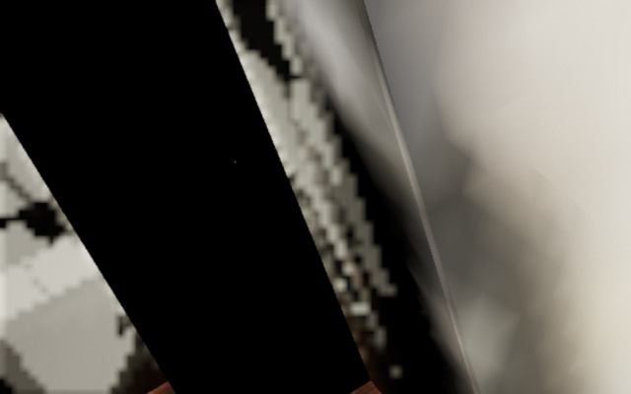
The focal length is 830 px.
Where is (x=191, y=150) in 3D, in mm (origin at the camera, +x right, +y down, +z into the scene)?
(-404, -153, 2721)

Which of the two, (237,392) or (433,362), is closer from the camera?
(433,362)

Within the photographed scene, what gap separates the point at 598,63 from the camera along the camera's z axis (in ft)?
5.878

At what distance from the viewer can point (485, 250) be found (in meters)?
1.886

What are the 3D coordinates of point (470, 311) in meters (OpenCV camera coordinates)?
(0.363, 0.269, 1.952)

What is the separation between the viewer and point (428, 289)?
6.717ft

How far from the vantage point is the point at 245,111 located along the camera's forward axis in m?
2.747

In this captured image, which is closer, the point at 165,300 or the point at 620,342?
the point at 620,342

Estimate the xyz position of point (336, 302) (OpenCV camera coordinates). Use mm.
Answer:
(83, 417, 3278)

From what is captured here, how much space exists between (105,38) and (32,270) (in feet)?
4.349

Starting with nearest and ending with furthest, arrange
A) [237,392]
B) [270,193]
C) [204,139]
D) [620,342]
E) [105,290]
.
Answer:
[620,342]
[204,139]
[270,193]
[237,392]
[105,290]

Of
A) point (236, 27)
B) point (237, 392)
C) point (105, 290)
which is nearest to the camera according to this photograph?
point (236, 27)

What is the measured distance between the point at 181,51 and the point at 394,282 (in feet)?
3.159

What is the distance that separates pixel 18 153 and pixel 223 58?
1023 mm

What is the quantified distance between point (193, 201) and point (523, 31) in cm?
144.9

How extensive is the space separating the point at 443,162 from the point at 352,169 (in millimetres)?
433

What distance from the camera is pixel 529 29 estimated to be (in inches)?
65.75

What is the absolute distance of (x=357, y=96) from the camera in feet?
5.855

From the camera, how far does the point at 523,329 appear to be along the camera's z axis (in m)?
2.063

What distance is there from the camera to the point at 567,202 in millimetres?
1935

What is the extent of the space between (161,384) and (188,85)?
1.822 meters

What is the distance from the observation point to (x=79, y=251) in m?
3.443

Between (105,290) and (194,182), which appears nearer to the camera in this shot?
(194,182)
